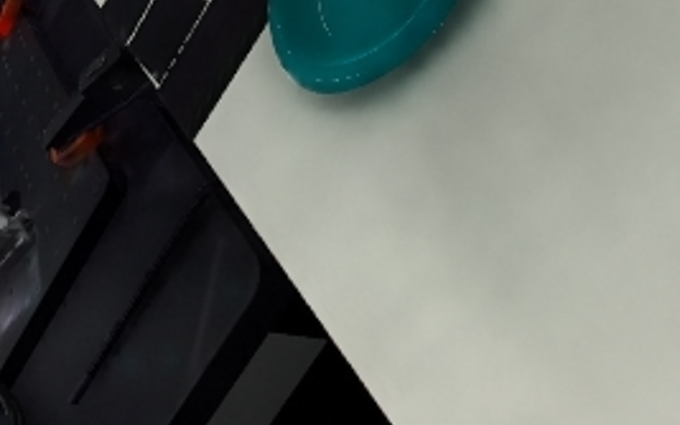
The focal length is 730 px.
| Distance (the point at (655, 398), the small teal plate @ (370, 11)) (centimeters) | 16.7 |
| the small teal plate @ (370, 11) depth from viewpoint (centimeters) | 26.3 |
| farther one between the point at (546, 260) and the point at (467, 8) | point at (467, 8) |
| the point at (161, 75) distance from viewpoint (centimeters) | 36.6 |
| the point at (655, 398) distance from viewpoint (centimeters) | 16.0 |
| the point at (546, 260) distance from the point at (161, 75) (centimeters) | 23.9 |
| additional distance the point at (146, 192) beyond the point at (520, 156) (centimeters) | 23.7 |
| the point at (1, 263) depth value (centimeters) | 50.3 |
